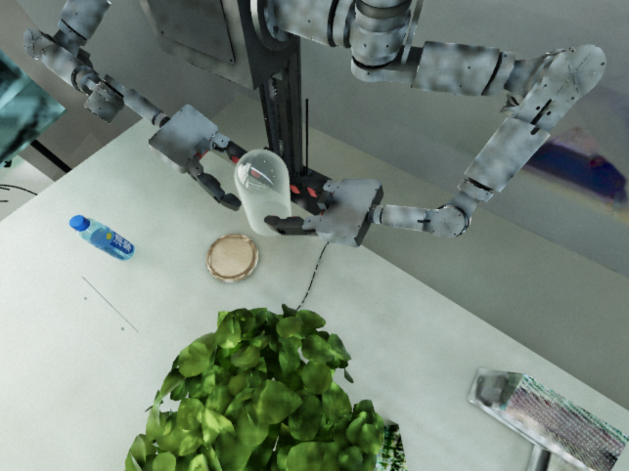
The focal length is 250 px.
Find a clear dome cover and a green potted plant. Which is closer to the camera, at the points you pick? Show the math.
Clear dome cover: at (261, 194), depth ≈ 65.8 cm
Green potted plant: at (301, 436), depth ≈ 40.0 cm
Compare the depths: 40.0 < 65.8
Closer: green potted plant
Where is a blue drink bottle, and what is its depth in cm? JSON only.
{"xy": [99, 237], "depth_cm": 71.7}
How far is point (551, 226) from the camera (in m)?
1.563
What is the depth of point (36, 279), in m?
0.832
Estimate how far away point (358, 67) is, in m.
0.484
